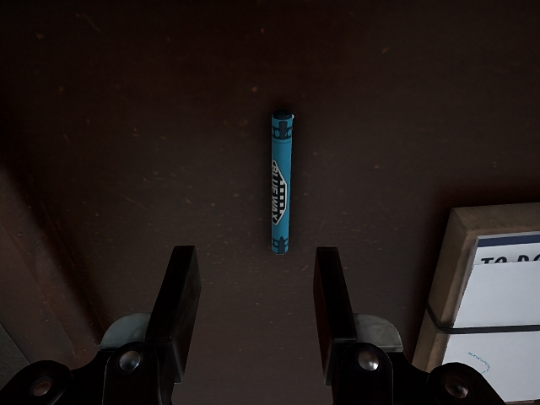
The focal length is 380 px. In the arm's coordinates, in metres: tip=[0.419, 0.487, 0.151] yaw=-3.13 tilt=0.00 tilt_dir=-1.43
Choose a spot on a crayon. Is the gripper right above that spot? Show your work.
Crayon: pixel (278, 213)
Where the gripper would land: (259, 181)
Error right in the picture: about 0.009 m
Error up in the picture: about -0.012 m
Picture right, in the arm's axes = (cos(yaw), sin(yaw)) = (cos(-3.13), sin(-3.13)) = (-1.000, -0.012)
Picture up, in the arm's axes = (-sin(yaw), cos(yaw)) = (0.012, -1.000)
Move = error right * picture right + error up * picture up = 0.009 * (-1.000, -0.012) + (-0.012) * (0.012, -1.000) = (-0.009, 0.012) m
New position = tip + move = (0.419, 0.487) + (-0.009, 0.012) = (0.410, 0.499) m
Length of the move = sqrt((-0.009)^2 + 0.012^2) = 0.015 m
Lined up (within 0.02 m)? 0.015 < 0.02, so yes
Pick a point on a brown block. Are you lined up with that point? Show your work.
Brown block: pixel (470, 228)
Where the gripper would land: (259, 181)
Error right in the picture: about 0.096 m
Error up in the picture: about -0.015 m
Picture right, in the arm's axes = (cos(yaw), sin(yaw)) = (cos(-3.13), sin(-3.13)) = (-1.000, -0.012)
Picture up, in the arm's axes = (-sin(yaw), cos(yaw)) = (0.012, -1.000)
Move = error right * picture right + error up * picture up = 0.096 * (-1.000, -0.012) + (-0.015) * (0.012, -1.000) = (-0.096, 0.014) m
New position = tip + move = (0.419, 0.487) + (-0.096, 0.014) = (0.323, 0.501) m
Length of the move = sqrt((-0.096)^2 + 0.014^2) = 0.097 m
Lined up (within 0.02 m)? 0.097 >= 0.02, so no
